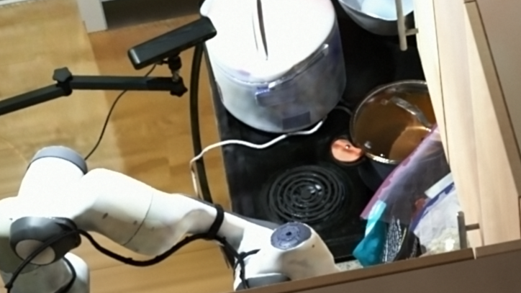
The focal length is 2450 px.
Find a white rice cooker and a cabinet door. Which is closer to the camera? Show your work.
White rice cooker: pixel (274, 4), depth ≈ 499.4 cm
Cabinet door: pixel (499, 186), depth ≈ 343.8 cm
Compare the depths: 343.8 < 499.4
Closer to the camera: cabinet door
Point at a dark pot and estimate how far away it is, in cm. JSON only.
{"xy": [353, 160], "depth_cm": 482.4}
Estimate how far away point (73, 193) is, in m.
4.12
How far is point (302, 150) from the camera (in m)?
5.07
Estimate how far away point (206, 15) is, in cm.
503.2
